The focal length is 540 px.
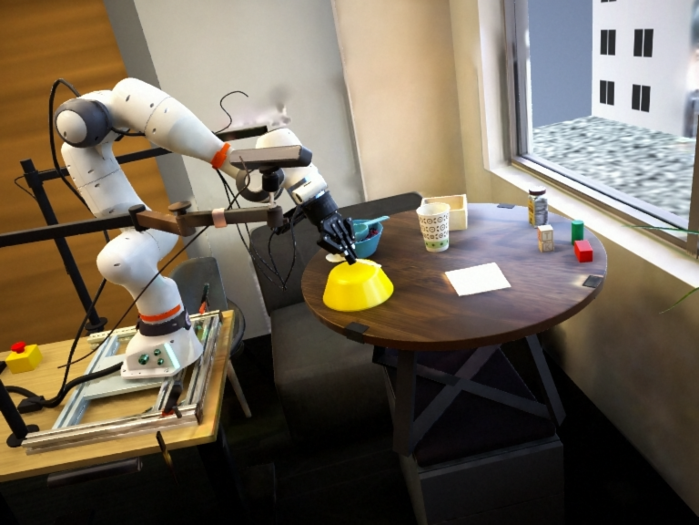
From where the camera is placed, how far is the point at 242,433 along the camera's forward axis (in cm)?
250.4

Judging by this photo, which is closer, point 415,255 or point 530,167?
point 415,255

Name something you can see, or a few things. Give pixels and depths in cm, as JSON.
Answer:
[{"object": "jar", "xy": [537, 205], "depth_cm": 144.0}, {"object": "yellow bowl", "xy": [340, 289], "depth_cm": 124.4}, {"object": "white napkin", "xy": [475, 278], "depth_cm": 126.9}, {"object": "white paper cup", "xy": [437, 229], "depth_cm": 140.3}]

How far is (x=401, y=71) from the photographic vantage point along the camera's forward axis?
282.9 centimetres

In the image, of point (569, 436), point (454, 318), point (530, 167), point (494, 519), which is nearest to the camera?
point (454, 318)

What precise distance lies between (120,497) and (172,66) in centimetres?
198.5

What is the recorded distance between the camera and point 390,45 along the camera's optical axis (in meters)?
2.770

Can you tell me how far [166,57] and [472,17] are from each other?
147.6 centimetres

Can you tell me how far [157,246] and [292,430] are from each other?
1161 millimetres

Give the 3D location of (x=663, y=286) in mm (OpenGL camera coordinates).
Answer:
(922, -71, -1576)

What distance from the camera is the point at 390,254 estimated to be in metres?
1.475

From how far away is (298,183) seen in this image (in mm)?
1198

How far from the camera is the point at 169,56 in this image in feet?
8.580

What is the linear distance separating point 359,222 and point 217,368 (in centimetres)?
57.9

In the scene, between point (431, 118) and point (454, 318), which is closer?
point (454, 318)

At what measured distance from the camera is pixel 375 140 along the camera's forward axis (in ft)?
9.671

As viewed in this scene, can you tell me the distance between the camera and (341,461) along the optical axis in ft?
7.330

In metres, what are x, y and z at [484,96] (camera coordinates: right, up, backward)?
(0.645, 0.793, -2.564)
